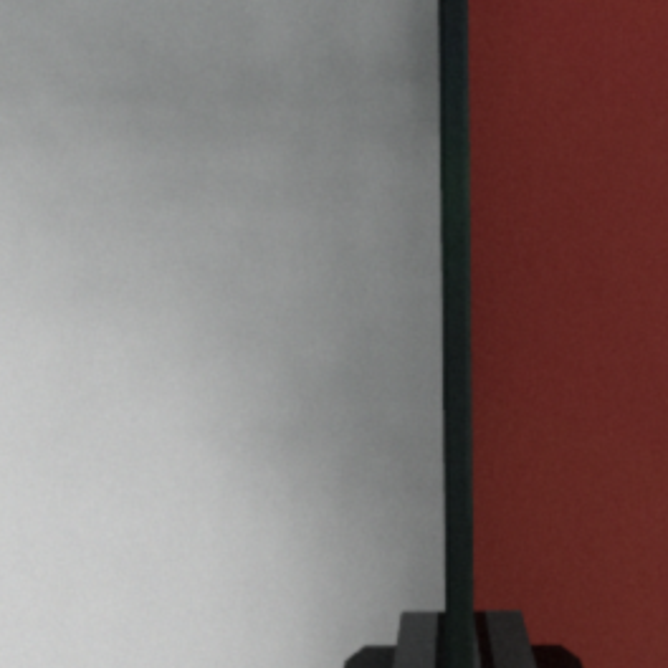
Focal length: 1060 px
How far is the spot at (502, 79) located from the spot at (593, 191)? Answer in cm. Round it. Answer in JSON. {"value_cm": 3}
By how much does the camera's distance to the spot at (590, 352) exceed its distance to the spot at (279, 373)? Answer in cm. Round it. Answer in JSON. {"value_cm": 4}
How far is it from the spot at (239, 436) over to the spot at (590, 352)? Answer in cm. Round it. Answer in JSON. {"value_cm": 8}
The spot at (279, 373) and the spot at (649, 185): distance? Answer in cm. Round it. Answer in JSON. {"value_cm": 9}
